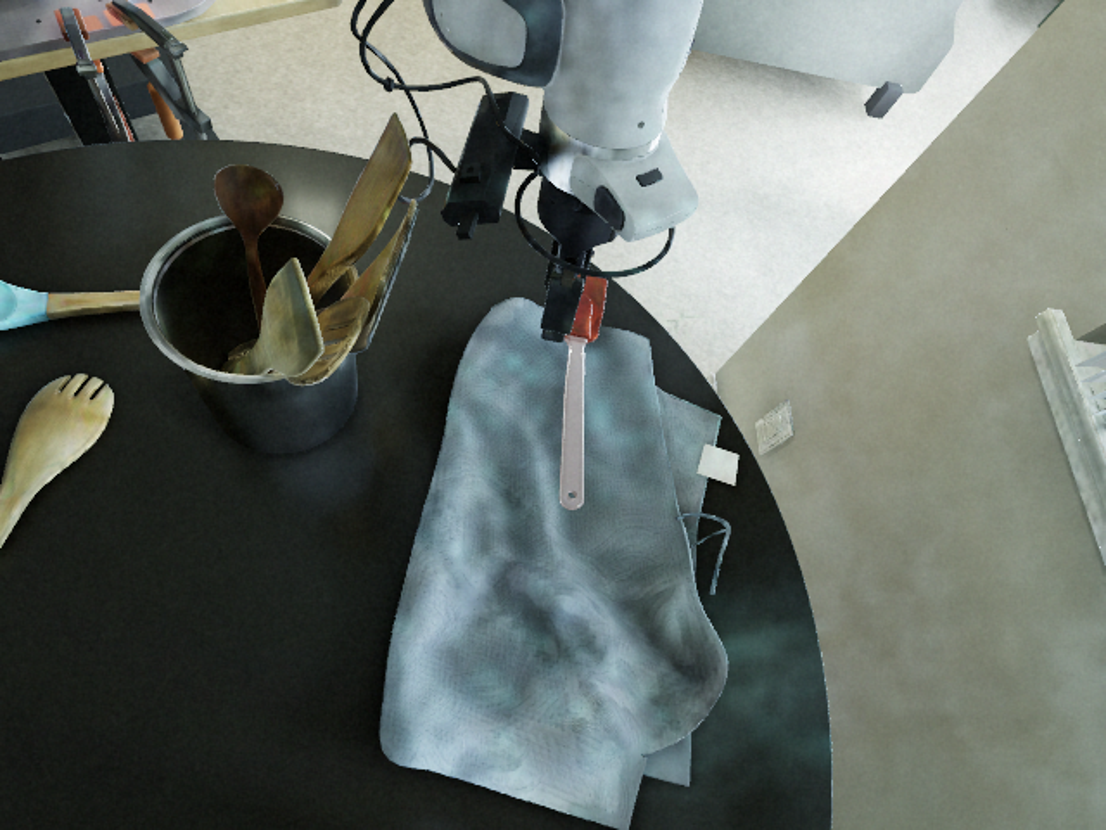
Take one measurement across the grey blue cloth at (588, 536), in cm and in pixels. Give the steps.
True span ≈ 43.4 cm
Edge pixels: (522, 800), (639, 334)
Span in pixels = √((639 − 522)² + (800 − 334)²) = 480 px
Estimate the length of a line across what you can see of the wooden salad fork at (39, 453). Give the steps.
True span ≈ 5.1 cm
Edge pixels: (15, 432), (60, 471)
Span in pixels = √((60 − 15)² + (471 − 432)²) = 60 px
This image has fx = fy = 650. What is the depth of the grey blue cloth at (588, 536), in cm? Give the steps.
Depth = focal length × true span / span in pixels = 650 × 43.4 / 480 = 58.8 cm
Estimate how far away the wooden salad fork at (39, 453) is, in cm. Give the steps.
Depth = focal length × true span / span in pixels = 650 × 5.1 / 60 = 55.2 cm
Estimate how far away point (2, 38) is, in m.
0.71
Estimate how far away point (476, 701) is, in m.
0.52
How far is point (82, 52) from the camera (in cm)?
70.2
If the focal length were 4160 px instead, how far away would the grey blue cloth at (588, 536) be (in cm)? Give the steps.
Depth = focal length × true span / span in pixels = 4160 × 43.4 / 480 = 376.1 cm
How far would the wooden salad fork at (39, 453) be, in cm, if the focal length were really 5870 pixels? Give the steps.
Depth = focal length × true span / span in pixels = 5870 × 5.1 / 60 = 498.9 cm
